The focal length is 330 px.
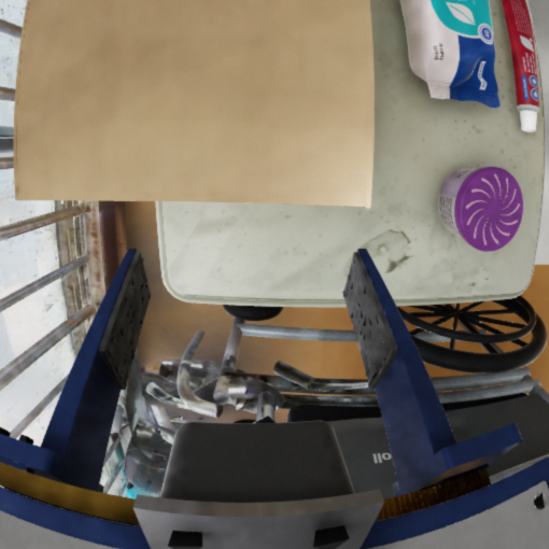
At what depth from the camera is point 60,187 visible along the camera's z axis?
0.486 ft

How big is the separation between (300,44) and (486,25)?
156mm

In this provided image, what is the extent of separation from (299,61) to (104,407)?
0.157 metres

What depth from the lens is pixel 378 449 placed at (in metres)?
0.353

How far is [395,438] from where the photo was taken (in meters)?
0.095

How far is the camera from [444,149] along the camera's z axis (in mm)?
233

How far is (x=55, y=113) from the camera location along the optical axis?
0.135 metres

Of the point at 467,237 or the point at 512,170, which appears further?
the point at 512,170

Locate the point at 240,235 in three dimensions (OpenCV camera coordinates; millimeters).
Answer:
(-27, -31, 263)

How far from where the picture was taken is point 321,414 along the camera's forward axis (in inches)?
17.17

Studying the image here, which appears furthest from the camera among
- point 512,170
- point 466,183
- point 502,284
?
point 502,284

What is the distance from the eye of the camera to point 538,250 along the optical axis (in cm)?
40.3

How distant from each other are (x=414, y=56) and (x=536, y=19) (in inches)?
15.26

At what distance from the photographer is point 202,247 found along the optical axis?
0.878 feet

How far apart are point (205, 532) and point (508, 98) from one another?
13.18 inches

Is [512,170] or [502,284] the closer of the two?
[512,170]

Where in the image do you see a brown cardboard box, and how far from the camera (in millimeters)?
[226,93], 132 millimeters

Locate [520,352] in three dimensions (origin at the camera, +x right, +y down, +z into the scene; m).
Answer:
(0.393, 0.139, 0.426)
